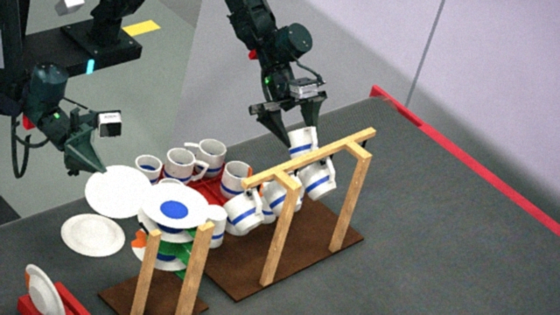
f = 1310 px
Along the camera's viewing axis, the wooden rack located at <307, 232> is 255 cm out.
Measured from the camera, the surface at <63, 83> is 234 cm away.
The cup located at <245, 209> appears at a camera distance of 229 cm.
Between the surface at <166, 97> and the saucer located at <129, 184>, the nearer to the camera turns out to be the saucer located at <129, 184>.
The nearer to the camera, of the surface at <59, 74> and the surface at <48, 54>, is the surface at <59, 74>.
